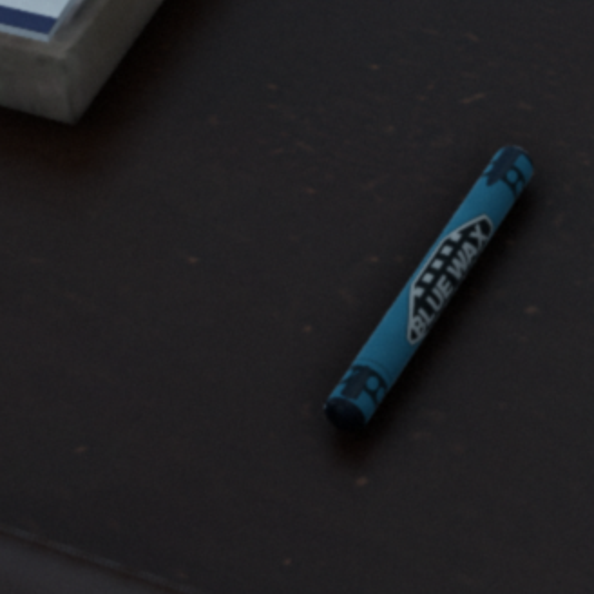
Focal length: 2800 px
As far as I can tell, the crayon near [482, 198] is 53.8 centimeters from the camera.
The distance from the camera to pixel [339, 303] is 53.3 centimeters.
Pixel [17, 261] appears at a camera distance of 54.5 centimeters.
Measured in 3D, the distance from pixel [444, 268] to the crayon near [482, 198] is 2.0 centimeters.
Pixel [444, 268] sits 52.6 centimeters from the camera.
